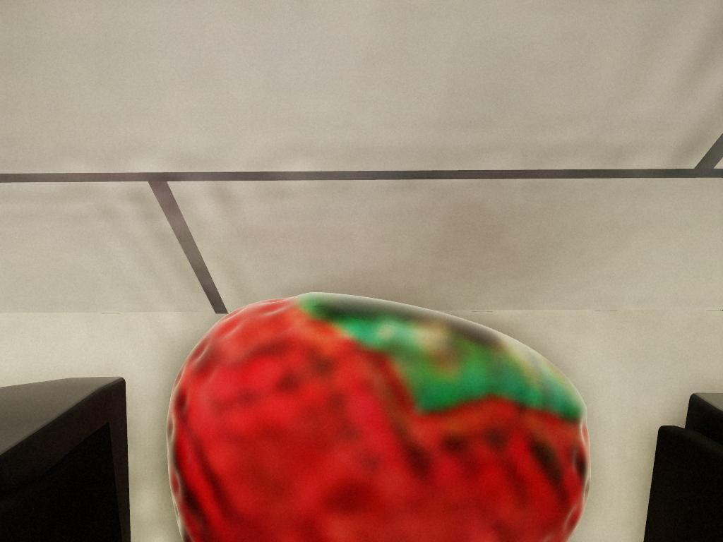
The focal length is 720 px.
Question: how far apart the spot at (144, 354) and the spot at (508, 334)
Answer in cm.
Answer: 5 centimetres

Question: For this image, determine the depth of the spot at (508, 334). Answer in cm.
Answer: 10 centimetres

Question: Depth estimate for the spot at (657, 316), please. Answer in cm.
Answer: 10 centimetres

